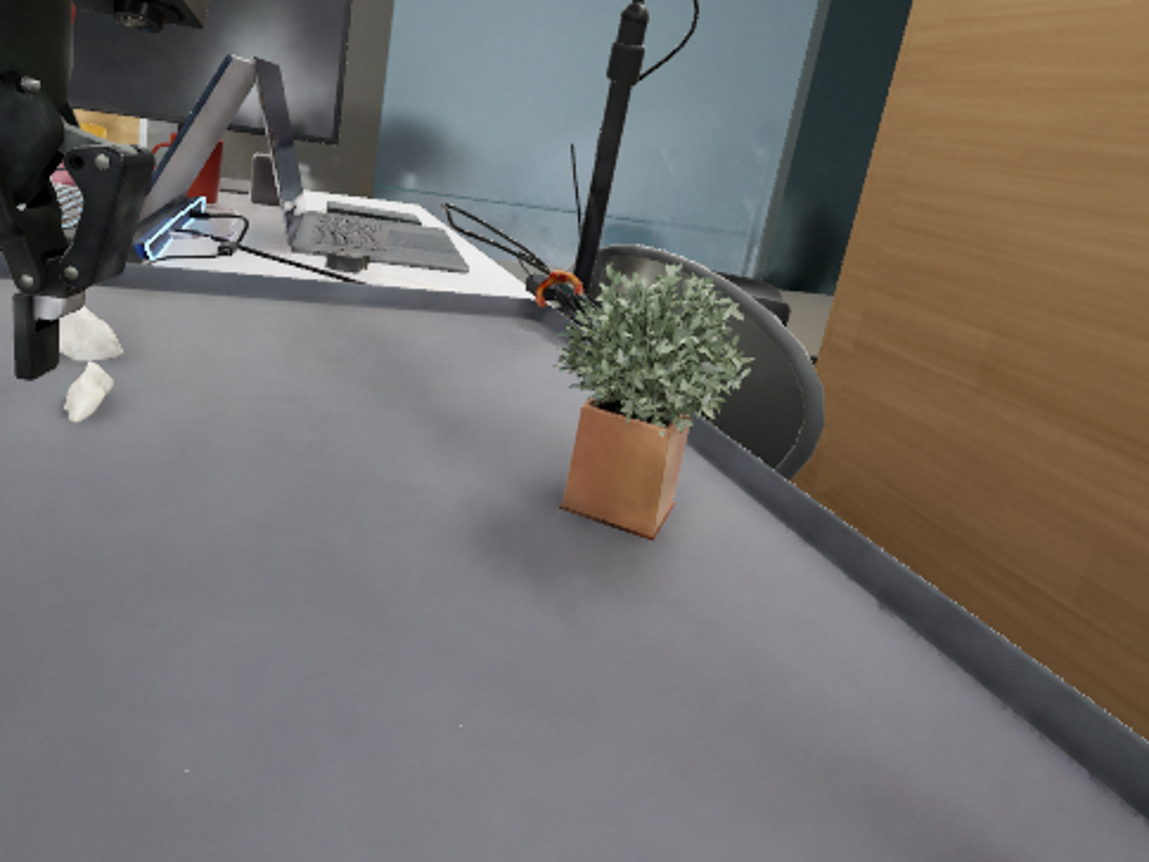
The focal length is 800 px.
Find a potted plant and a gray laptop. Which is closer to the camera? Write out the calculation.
Potted plant: pixel (619, 479), depth ≈ 46.7 cm
Gray laptop: pixel (309, 230), depth ≈ 123.6 cm
Compare the depths: 46.7 < 123.6
Answer: potted plant
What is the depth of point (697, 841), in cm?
27.1
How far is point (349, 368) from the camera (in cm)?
67.6
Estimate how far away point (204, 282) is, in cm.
82.0
